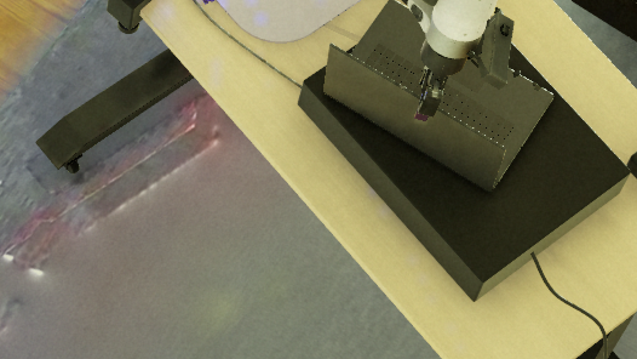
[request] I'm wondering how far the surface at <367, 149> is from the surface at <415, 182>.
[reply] about 0.10 m
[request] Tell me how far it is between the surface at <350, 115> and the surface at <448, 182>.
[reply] about 0.21 m
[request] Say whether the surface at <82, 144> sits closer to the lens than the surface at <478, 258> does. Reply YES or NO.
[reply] NO
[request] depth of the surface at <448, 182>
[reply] about 4.57 m
